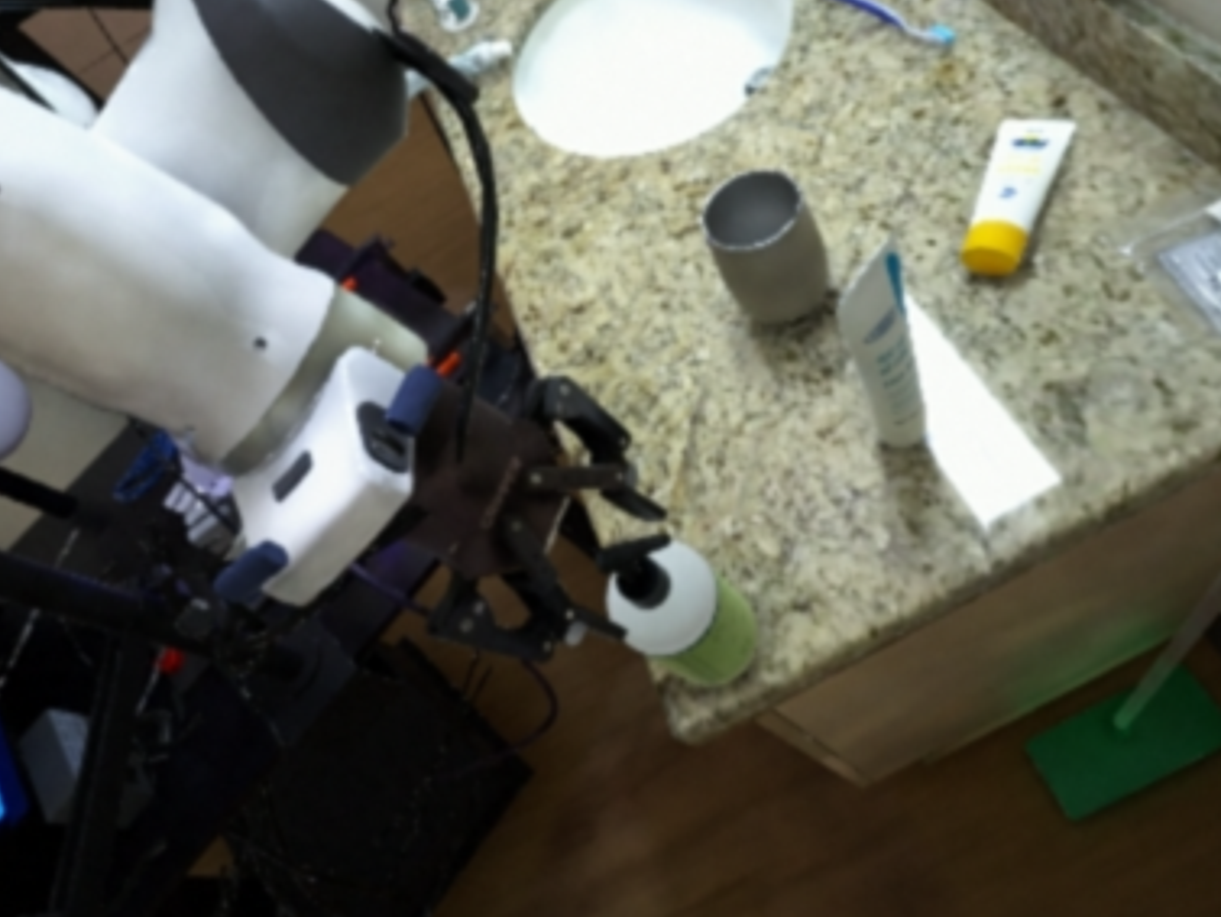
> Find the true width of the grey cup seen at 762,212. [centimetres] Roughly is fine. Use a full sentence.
A gripper closing on the grey cup seen at 762,212 needs an opening of about 8 cm.
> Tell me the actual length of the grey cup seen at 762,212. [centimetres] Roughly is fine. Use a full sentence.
End to end, the grey cup seen at 762,212 spans about 12 cm.
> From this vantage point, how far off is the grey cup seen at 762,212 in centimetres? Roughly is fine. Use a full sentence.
The camera sees the grey cup seen at 762,212 at a depth of 68 cm.
